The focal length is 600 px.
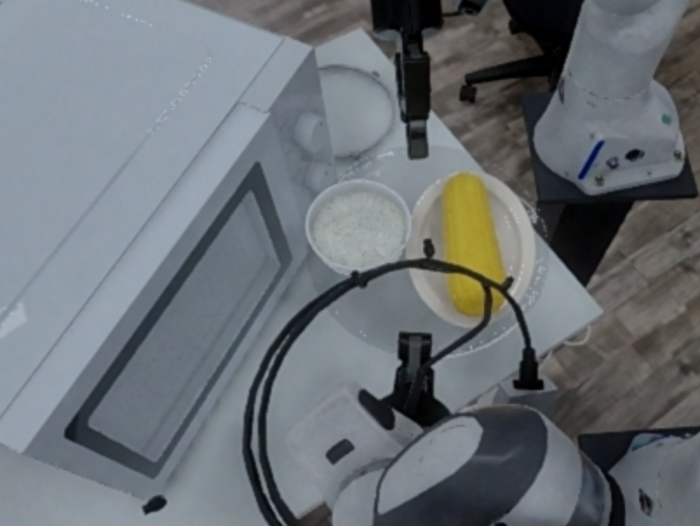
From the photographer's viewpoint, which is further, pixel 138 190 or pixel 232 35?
pixel 232 35

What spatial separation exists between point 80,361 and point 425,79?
15.99 inches

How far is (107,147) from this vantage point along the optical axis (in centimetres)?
59.9

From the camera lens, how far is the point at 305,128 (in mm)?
669

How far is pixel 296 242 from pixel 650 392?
111.9 cm

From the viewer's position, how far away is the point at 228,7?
2.234 m

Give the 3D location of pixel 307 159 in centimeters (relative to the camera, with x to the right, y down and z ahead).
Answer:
(-4.2, -11.3, 72.4)

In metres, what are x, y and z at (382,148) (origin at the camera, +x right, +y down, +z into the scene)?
(0.053, -0.161, 0.912)

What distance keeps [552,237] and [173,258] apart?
0.675 m

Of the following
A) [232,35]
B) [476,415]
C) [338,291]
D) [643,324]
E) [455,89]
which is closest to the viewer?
[476,415]

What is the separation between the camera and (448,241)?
0.588m

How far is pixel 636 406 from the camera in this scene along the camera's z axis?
1.414 m

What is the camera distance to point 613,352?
1493mm

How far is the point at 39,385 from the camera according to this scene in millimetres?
489

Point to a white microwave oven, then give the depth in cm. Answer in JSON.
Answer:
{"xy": [150, 237], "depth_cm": 54.9}

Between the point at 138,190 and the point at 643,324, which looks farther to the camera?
the point at 643,324

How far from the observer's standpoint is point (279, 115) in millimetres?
634

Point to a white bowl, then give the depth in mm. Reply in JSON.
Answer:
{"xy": [373, 187], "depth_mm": 617}

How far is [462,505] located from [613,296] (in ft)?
4.866
